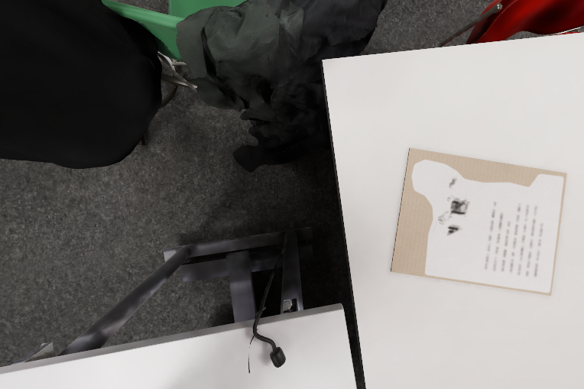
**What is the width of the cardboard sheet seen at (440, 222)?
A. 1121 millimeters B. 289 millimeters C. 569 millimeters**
B

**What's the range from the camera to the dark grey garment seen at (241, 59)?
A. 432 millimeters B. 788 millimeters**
A

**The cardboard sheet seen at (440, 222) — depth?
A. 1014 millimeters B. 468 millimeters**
B

